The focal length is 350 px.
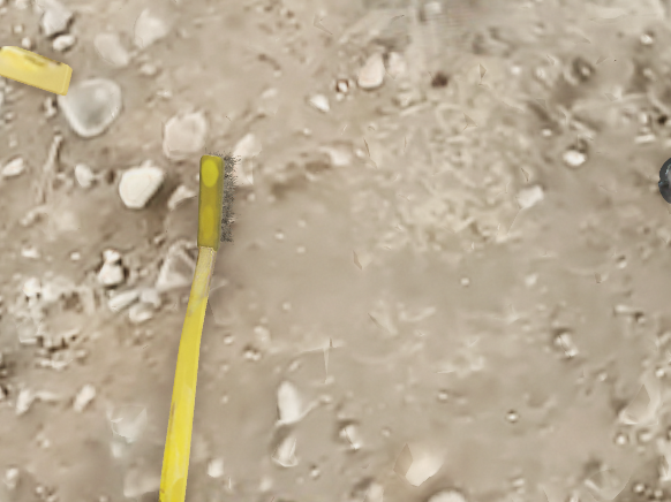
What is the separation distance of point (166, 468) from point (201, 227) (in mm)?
121

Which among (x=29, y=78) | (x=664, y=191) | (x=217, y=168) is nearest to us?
(x=217, y=168)

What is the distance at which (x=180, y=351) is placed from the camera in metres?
0.162

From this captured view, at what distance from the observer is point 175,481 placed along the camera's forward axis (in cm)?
16.5

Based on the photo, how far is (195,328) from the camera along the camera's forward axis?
0.535ft

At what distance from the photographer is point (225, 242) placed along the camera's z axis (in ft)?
0.613

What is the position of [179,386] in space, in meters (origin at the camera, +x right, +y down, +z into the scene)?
(-0.076, 0.066, 0.163)

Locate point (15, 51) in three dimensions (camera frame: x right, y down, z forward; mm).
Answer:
(-176, -110, 185)

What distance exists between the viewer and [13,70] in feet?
0.604

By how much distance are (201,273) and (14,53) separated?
0.535 feet

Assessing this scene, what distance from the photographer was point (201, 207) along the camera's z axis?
165mm

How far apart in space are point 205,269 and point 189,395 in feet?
0.203

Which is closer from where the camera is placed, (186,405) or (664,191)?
(186,405)

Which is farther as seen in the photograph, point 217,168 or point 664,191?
point 664,191

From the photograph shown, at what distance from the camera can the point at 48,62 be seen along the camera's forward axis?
7.32 inches

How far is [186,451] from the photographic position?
0.540 ft

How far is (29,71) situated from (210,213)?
135 mm
